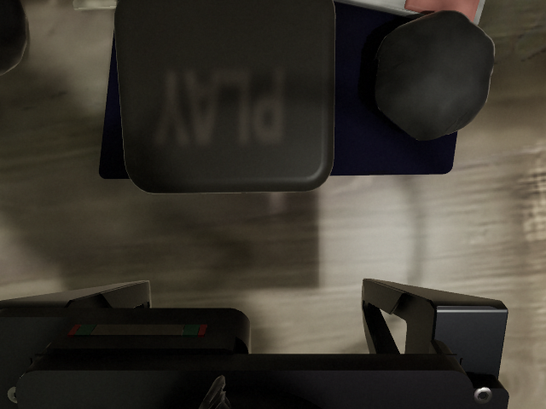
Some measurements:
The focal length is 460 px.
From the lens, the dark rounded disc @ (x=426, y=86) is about 18.3cm away.
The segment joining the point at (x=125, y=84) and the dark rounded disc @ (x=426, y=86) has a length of 11.9cm.
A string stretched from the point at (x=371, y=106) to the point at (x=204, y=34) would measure 8.1cm.
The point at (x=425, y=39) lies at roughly 18.1cm from the camera.
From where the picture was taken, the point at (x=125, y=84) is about 17.9cm away.
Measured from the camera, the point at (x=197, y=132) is 18.2cm away.
